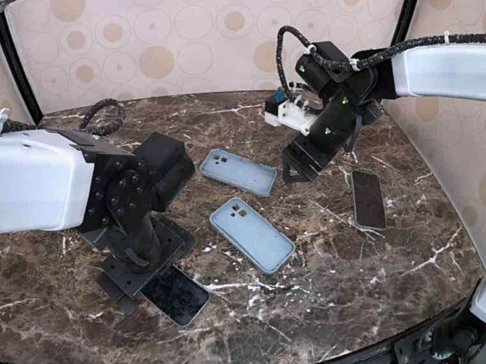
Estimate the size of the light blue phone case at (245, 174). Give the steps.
True size ≈ 15.2 cm
Edges: (205, 159), (272, 184)
Size in the image = sqrt((272 - 205)^2 + (184 - 159)^2) = 72 px
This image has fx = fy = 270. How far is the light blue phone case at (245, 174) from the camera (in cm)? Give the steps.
Depth = focal length * true size / size in the image = 270 * 15.2 / 72 = 57.0 cm
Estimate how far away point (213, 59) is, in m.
0.719
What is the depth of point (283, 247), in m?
0.440
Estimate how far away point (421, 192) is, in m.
0.528
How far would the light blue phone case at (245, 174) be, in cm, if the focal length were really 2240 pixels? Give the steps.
Depth = focal length * true size / size in the image = 2240 * 15.2 / 72 = 472.9 cm
